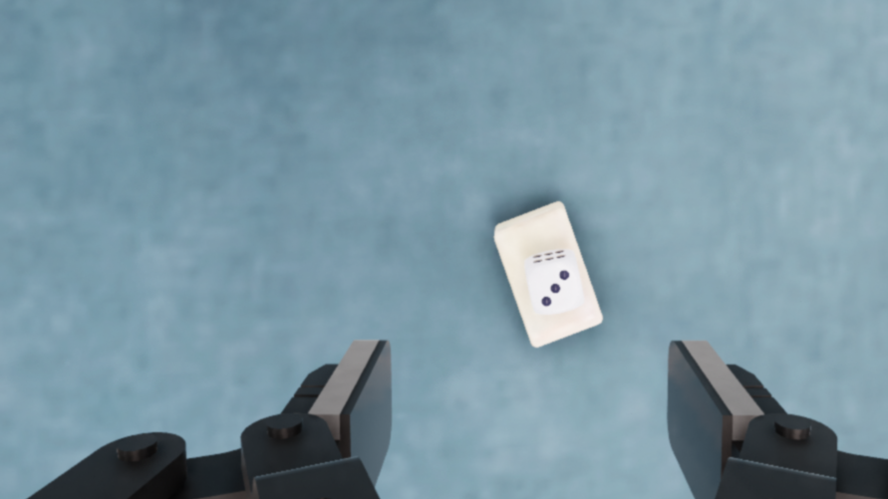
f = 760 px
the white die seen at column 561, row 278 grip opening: 0.017 m
